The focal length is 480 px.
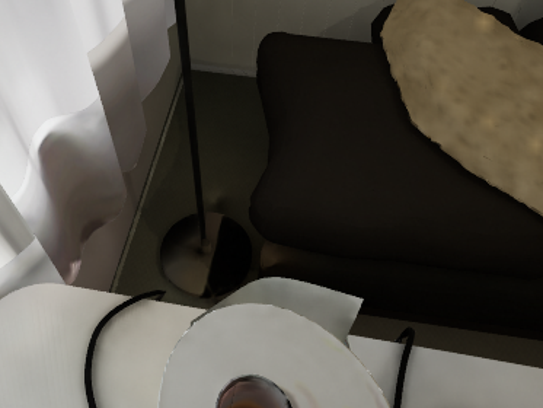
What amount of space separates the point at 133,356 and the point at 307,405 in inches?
13.06

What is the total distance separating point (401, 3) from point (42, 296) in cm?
129.3

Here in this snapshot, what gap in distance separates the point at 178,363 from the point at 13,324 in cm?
37.6

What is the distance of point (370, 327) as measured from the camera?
135.4 cm

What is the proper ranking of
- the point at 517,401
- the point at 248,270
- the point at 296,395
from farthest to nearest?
the point at 248,270 > the point at 517,401 > the point at 296,395

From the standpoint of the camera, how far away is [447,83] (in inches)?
47.31

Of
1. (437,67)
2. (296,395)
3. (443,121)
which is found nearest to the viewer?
(296,395)

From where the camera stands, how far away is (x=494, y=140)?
1.10m

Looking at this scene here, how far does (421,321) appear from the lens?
1.36 metres

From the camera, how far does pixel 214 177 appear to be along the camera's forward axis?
1592mm

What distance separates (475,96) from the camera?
1182 mm

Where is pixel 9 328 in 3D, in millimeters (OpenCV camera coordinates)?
(-300, 142, 526)

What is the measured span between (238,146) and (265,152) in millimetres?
100

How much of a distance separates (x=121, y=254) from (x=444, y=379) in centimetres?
106.9

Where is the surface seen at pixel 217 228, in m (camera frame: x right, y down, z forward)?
(-0.168, 0.073, 1.453)

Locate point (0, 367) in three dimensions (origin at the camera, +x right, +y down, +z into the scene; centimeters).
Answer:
(-29.5, 17.8, 50.2)

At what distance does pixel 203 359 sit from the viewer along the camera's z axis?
0.829 feet

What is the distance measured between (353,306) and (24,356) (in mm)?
404

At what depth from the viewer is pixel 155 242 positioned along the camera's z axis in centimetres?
143.6

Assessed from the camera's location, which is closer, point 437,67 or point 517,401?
point 517,401

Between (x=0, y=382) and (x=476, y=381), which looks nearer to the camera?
(x=0, y=382)

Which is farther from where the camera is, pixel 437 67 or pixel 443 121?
pixel 437 67

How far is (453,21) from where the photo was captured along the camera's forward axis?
53.24 inches
